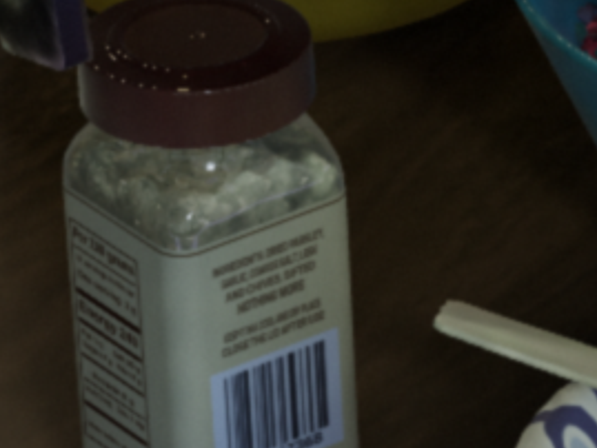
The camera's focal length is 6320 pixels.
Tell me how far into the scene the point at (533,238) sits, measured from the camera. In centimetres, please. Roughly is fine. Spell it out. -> One hundred thirty-four centimetres.
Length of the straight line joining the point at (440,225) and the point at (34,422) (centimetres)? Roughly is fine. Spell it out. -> Eleven centimetres.
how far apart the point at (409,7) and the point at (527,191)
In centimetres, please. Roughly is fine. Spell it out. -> Seven centimetres.
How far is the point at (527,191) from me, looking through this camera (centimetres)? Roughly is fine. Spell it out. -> One hundred thirty-six centimetres.
